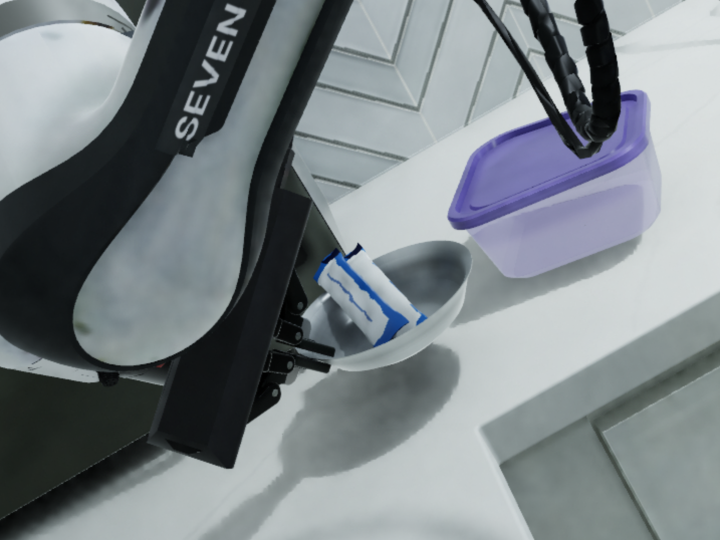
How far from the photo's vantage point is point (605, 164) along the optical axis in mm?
678

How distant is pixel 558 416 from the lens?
2.032ft

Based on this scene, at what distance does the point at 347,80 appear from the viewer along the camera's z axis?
3.869 ft

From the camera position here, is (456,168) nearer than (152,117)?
No

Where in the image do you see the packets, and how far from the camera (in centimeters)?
(383, 310), 67.0 centimeters

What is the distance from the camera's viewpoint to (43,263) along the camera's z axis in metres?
0.331

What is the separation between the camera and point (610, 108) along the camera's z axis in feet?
1.229

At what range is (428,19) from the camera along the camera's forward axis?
3.828 ft

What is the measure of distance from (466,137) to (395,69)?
115 millimetres

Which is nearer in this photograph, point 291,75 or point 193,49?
point 193,49

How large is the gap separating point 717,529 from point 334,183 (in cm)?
66.0

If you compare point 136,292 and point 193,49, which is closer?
point 193,49

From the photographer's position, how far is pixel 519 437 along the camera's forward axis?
2.038 feet

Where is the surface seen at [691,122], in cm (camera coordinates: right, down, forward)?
(28.2, -12.5, 85.3)

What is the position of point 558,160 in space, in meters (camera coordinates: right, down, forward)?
(0.145, -0.080, 0.735)

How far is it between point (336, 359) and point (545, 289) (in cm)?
17.5

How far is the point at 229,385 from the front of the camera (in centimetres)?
46.9

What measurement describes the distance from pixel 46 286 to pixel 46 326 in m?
0.017
